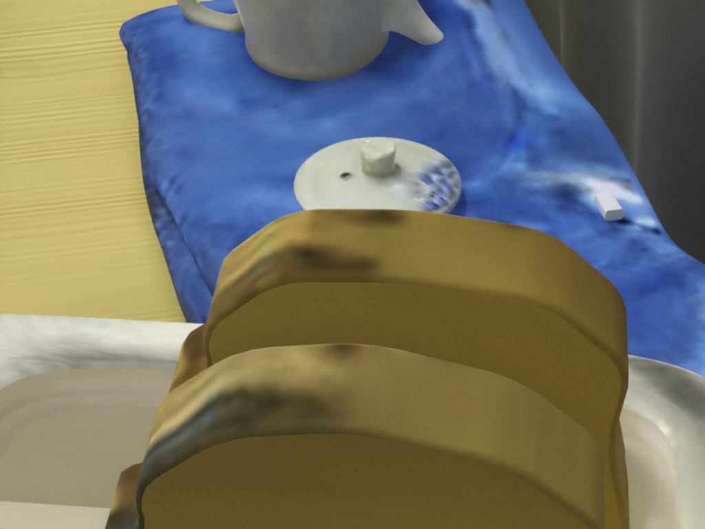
Question: Compute the depth of the surface at <527, 304> in camera coordinates. Answer in cm.
Answer: roughly 35.5 cm

Question: Say which is more distant from the camera: the surface at <193, 56> or the surface at <484, 305>.
Answer: the surface at <193, 56>

Question: What is the depth value of the surface at <353, 436>, in cm?
Answer: roughly 32.1 cm

Question: depth from camera for the surface at <504, 326>
Answer in cm.
Answer: roughly 35.9 cm

Question: From the surface at <527, 304>, how far is the surface at <504, 326>, in cm?
Answer: roughly 0.7 cm

Question: please estimate depth for the surface at <240, 89>
Answer in cm.
Answer: roughly 78.4 cm

Question: What's the distance from my viewpoint to the surface at <438, 167>, in cm?
Answer: roughly 69.1 cm

